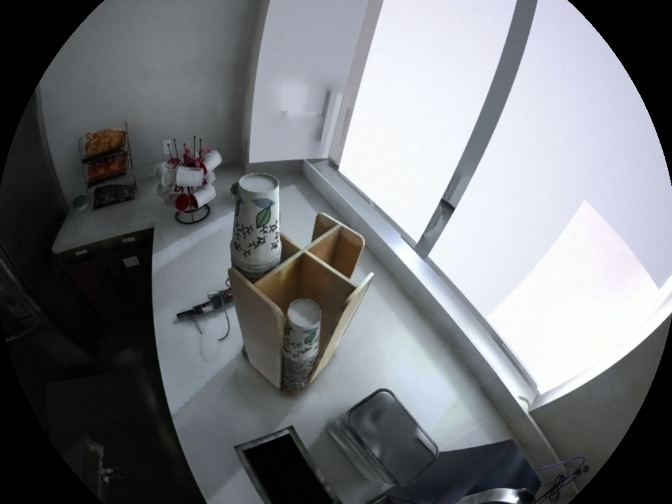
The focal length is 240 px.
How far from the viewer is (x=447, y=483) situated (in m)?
0.299

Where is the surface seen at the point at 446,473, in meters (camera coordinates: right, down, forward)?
(0.269, 0.539, 0.346)

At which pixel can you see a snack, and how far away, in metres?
(105, 140), 0.765 metres

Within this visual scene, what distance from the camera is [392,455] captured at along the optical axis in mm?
361

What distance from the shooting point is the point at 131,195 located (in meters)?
1.048

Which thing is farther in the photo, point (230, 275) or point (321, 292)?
point (321, 292)

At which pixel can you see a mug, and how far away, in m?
[181, 205], 0.962 m

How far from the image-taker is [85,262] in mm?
844

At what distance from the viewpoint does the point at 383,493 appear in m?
0.405

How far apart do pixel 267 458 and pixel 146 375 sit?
1.139 metres

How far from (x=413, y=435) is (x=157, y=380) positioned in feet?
5.304

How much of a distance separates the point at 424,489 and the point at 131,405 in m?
1.725

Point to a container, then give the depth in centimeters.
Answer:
(397, 457), 35.8 centimeters

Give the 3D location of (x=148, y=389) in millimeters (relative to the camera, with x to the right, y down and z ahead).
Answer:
(-1253, 920, 1032)

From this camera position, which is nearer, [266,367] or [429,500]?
[429,500]

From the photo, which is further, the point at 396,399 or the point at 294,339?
the point at 396,399

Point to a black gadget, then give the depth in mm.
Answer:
(220, 300), 740 mm

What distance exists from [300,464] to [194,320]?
0.686m

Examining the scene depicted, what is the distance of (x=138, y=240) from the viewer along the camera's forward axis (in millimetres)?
1016

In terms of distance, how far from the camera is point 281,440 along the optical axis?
0.704 metres

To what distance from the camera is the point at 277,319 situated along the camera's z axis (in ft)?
1.048
